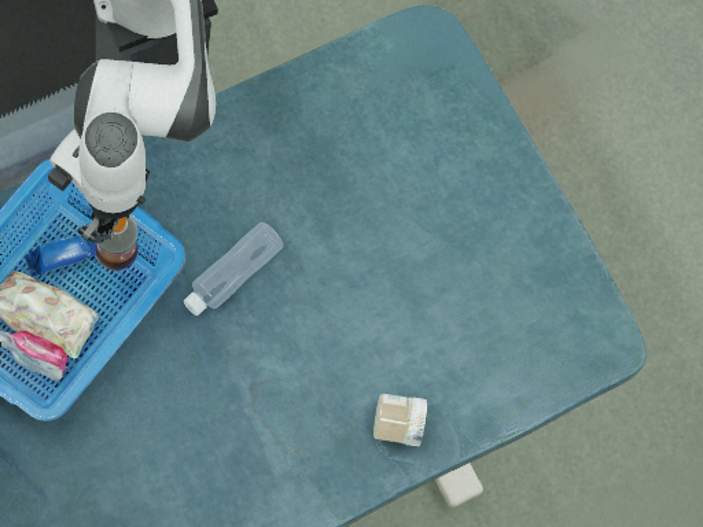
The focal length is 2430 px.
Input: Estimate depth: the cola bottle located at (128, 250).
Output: Approximately 352 centimetres.
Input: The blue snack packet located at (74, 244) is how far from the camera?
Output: Estimated at 369 centimetres.
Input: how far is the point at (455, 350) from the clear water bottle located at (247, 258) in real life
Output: About 35 centimetres apart.
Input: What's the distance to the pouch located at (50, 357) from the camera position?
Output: About 360 centimetres.
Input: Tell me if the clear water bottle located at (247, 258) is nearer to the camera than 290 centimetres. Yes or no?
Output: no
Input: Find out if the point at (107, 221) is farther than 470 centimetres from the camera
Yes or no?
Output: no
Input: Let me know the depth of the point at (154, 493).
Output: Maybe 363 centimetres.
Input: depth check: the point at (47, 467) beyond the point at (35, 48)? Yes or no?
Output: no
